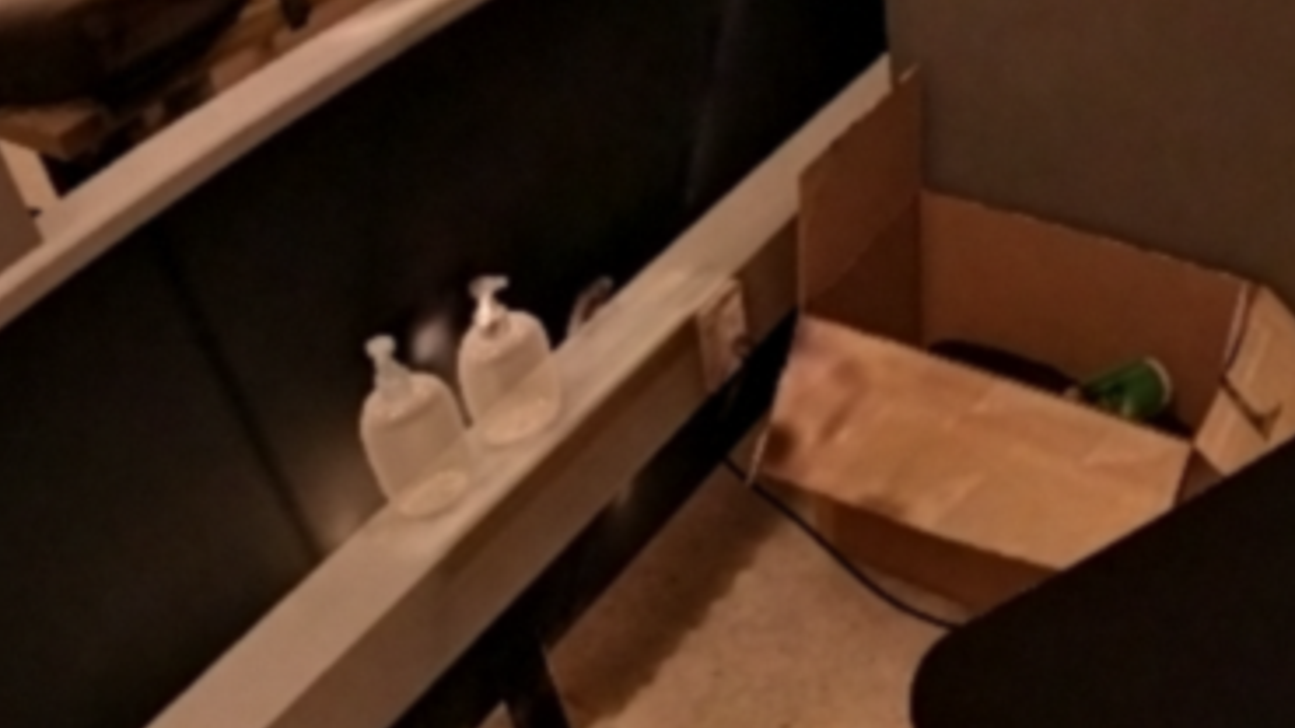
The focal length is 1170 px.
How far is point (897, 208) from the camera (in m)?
1.276
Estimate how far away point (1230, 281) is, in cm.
108.8
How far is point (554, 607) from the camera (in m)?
1.287
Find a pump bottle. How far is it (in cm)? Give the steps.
Pixel: (519, 390)
Edge pixels: (458, 369), (549, 346)
Apparent span = √((549 − 458)² + (369 − 346)²) = 94 px
True span ≈ 8.4 cm
Depth = focal length × true span ÷ apparent span = 1170 × 8.4 ÷ 94 = 104.6 cm
